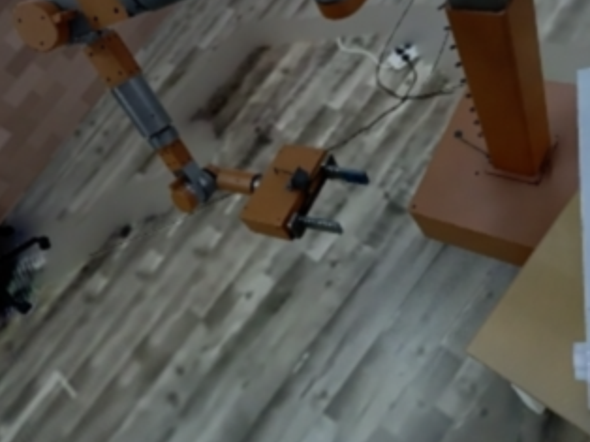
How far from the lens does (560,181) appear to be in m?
1.483

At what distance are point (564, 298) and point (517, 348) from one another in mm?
123

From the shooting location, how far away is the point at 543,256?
919 millimetres

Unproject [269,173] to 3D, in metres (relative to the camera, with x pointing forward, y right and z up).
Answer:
(0.902, -0.035, 0.074)

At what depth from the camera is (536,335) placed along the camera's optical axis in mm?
864

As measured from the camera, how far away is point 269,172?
905 millimetres

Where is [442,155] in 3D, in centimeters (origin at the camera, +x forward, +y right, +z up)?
(172.5, 49.8, 21.2)

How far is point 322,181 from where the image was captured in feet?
2.894

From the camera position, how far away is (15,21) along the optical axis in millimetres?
791

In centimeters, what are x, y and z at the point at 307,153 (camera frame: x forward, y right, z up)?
(89.4, 2.7, 10.8)

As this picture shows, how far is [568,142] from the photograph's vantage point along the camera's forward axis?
1.527 metres

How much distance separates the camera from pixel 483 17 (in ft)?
3.531

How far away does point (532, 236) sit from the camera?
4.765ft
